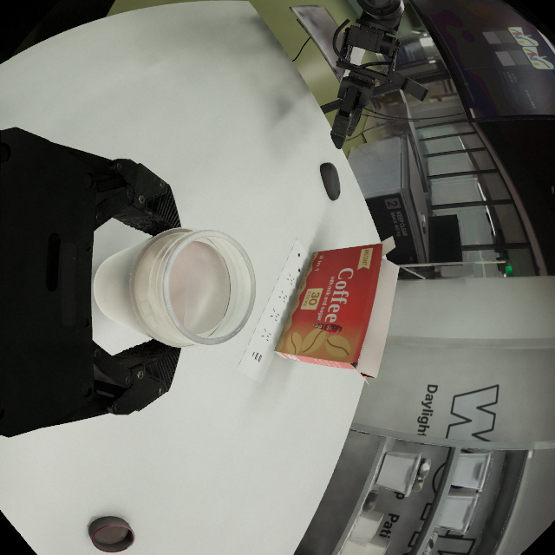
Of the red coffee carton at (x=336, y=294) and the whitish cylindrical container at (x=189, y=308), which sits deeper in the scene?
The red coffee carton.
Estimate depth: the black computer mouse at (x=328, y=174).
61.4cm.
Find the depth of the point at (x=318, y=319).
44.5cm.
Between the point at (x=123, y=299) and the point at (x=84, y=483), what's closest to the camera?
The point at (x=123, y=299).
